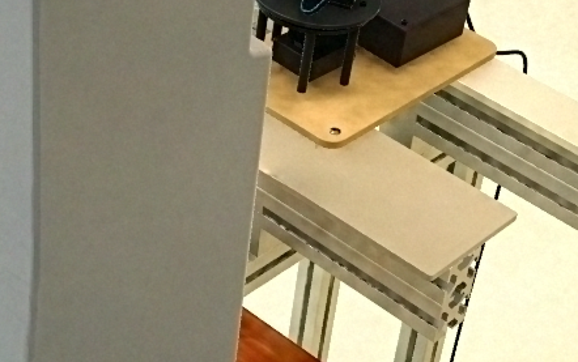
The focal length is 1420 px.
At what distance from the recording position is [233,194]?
0.690 metres

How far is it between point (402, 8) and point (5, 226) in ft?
2.091

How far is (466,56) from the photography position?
120.7cm

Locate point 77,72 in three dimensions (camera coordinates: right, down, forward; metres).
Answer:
(-0.083, -0.042, 0.558)

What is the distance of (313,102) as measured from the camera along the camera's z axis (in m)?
1.133

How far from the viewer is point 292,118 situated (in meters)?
1.114

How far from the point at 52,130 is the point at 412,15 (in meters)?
0.650

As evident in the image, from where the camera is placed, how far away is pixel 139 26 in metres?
0.573

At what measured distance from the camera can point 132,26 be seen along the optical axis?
22.43 inches

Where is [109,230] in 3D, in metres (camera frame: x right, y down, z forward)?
(-0.079, 0.022, 0.626)

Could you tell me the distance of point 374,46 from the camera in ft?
3.877

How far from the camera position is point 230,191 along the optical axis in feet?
2.253

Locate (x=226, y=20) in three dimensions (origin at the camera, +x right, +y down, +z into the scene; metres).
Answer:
(-0.027, -0.070, 0.616)

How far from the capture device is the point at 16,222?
23.34 inches
